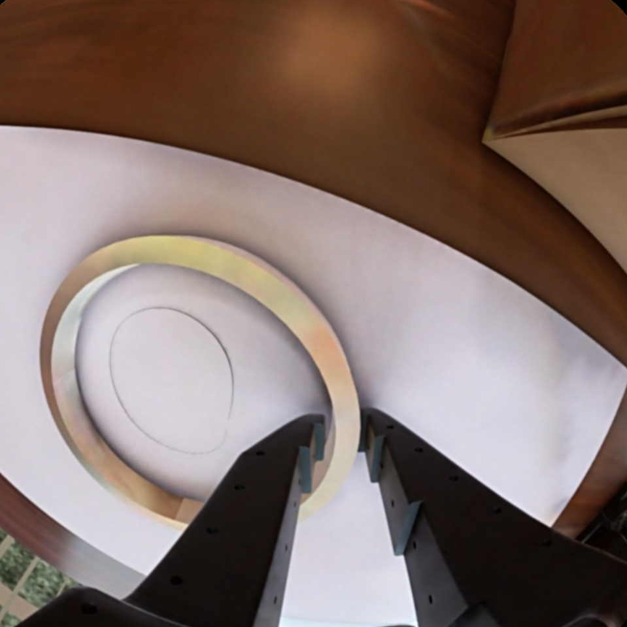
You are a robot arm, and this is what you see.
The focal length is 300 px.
Query: Could you work out the distance between point (266, 334) and the cream ring at (95, 449), in inches?
Result: roughly 2.8 inches
Query: Give me the range from the camera to the cream ring at (95, 449). Answer in inches.
Result: roughly 2.9 inches
Query: If I'm looking through this camera, how far away is point (522, 405), in inches?
Result: roughly 3.1 inches
Query: Quick sanity check: point (610, 308) more than 7 inches out from the camera? Reply YES or NO.
Result: NO
